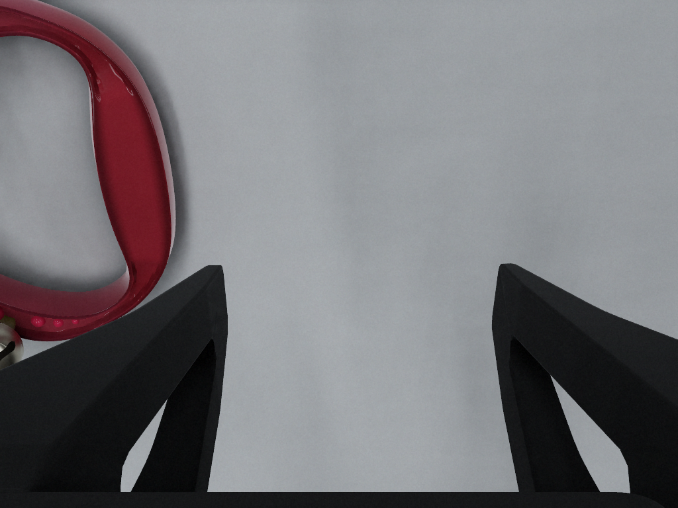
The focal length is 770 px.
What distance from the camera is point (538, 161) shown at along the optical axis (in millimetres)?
222

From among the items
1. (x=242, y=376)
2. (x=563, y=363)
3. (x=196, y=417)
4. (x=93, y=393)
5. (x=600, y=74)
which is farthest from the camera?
(x=242, y=376)

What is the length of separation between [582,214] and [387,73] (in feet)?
0.243

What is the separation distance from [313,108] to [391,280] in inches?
2.46

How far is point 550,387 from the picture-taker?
0.127 m

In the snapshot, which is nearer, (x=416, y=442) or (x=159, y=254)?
(x=159, y=254)

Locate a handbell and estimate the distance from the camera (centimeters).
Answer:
(120, 164), 20.6 centimeters

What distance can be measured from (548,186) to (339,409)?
0.108 m

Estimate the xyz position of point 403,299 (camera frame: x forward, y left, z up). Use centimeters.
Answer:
(24.9, -2.1, -1.5)

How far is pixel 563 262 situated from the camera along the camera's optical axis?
0.788ft

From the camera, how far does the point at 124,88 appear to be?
0.197 metres

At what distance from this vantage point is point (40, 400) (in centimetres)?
7.5

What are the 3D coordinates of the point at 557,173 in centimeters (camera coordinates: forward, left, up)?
(22.4, -6.3, 2.3)

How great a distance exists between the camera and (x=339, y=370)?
26.5 cm

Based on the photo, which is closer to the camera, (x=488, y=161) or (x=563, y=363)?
(x=563, y=363)

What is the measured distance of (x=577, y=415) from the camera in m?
0.275

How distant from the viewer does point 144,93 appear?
20.1 centimetres

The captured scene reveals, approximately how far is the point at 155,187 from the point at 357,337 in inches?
3.37
